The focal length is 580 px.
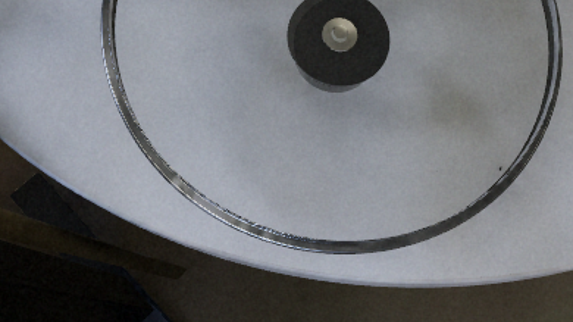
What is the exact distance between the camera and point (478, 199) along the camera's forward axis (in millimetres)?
284

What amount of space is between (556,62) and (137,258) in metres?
0.50

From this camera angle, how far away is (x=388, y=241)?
0.921 ft

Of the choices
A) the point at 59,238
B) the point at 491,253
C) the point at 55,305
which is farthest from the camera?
the point at 55,305

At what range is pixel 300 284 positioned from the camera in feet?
3.54

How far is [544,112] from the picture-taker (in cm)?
29.3

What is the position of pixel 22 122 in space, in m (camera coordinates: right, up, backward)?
(-0.174, 0.026, -0.412)

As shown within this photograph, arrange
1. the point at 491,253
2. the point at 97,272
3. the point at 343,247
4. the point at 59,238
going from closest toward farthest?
the point at 343,247
the point at 491,253
the point at 59,238
the point at 97,272

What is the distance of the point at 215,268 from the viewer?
1.11 meters

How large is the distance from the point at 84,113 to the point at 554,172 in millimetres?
314

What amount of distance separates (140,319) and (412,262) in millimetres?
757

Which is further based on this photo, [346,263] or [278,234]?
[346,263]

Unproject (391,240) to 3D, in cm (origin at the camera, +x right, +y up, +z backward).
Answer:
(5.1, -3.9, -28.1)

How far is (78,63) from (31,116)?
47 mm

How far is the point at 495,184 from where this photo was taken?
28.6 cm

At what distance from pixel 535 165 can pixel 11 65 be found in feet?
1.19

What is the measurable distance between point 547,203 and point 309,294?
758mm

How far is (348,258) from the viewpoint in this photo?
359 millimetres

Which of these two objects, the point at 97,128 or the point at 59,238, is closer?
the point at 97,128

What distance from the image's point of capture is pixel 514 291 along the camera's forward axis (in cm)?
102.6

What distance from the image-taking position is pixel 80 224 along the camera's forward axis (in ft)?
3.59

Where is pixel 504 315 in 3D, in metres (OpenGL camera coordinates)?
(0.392, -0.278, -1.016)
